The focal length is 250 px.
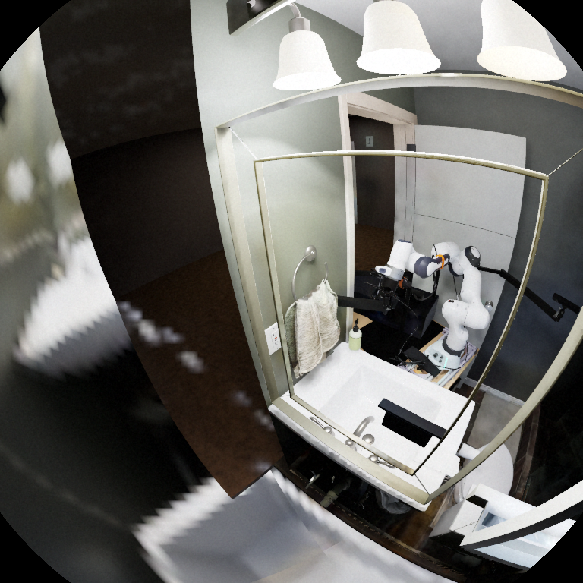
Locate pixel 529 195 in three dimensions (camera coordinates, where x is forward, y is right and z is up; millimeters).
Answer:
(962, 1445, 583)

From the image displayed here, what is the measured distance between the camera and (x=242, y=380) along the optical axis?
2.254m

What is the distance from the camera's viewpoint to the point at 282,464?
1507mm

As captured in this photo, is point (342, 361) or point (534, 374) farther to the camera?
point (534, 374)

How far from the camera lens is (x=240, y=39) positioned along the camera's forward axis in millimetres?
430

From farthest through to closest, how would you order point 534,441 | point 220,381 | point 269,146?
point 220,381
point 534,441
point 269,146

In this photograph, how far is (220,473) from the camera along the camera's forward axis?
57.29 inches

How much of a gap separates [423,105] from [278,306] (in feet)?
5.420

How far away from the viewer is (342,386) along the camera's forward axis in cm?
107.6

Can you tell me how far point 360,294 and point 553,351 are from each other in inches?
64.45

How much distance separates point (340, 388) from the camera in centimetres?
106.6

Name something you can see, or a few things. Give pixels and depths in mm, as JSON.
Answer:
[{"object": "hand towel", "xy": [309, 338], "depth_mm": 913}]

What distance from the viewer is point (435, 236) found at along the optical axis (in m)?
1.501

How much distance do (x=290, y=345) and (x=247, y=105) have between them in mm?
824

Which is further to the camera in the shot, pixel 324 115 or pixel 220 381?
pixel 220 381

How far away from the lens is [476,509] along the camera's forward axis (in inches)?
19.77

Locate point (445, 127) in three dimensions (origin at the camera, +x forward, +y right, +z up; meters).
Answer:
(1.100, 0.932, 0.996)

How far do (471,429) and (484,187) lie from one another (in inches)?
69.69
